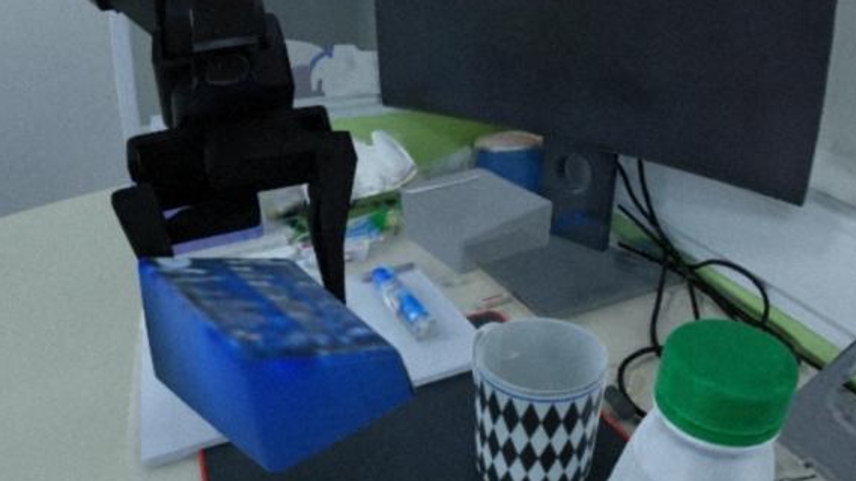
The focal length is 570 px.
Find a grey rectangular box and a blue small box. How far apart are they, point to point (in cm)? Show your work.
Grey rectangular box: pixel (464, 221), depth ≈ 64.0 cm
Blue small box: pixel (206, 326), depth ≈ 17.6 cm
Offset in the image plane ≈ 12.9 cm
Depth offset = 64.0 − 17.6 = 46.4 cm
Total distance = √(offset in the image plane² + depth offset²) = √(12.9² + 46.4²) = 48.2 cm
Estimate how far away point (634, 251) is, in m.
0.678
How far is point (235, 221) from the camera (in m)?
0.277
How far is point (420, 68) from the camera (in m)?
0.656
